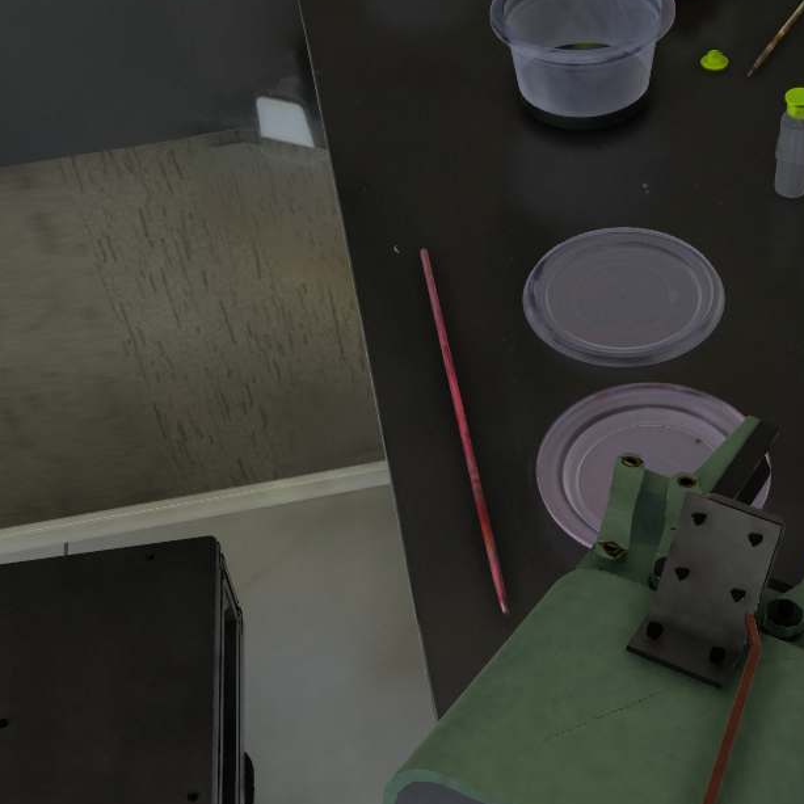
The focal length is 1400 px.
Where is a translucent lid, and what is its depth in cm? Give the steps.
Location: (623, 281)
Edge pixels: (523, 297), (724, 297)
Size in the image = 724 - 523 = 201 px
Actual size ≈ 10.0 cm
Depth = focal length * actual size / size in the image = 1400 * 10.0 / 201 = 69.7 cm
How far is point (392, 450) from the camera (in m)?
0.643
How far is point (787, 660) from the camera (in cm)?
37.7
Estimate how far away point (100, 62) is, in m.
1.311
